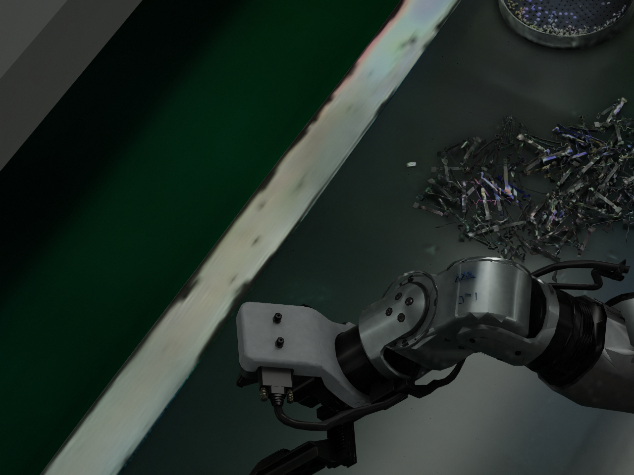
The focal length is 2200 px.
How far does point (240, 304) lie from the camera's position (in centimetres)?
175.4

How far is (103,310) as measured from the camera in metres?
1.762

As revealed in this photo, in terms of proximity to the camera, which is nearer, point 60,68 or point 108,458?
point 60,68

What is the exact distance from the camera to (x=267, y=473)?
151.8cm

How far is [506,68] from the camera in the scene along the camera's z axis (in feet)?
6.172

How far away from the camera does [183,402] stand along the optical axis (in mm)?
1703

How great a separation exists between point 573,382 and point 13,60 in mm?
813

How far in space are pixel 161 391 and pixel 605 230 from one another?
380 millimetres

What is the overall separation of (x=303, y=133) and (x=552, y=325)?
472 millimetres

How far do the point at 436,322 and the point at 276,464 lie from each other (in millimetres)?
166

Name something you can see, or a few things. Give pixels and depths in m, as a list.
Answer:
- round screw tray (593, 18): 1.897 m

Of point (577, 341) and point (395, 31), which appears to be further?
point (395, 31)

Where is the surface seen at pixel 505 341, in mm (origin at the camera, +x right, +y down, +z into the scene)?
(122, 67, 1421)

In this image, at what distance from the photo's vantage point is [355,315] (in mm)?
1741

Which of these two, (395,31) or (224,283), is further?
(395,31)

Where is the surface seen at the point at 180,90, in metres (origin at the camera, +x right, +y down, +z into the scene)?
(-0.118, -0.126, 1.893)

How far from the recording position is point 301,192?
1813 millimetres

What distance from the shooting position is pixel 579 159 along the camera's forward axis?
1.813 metres
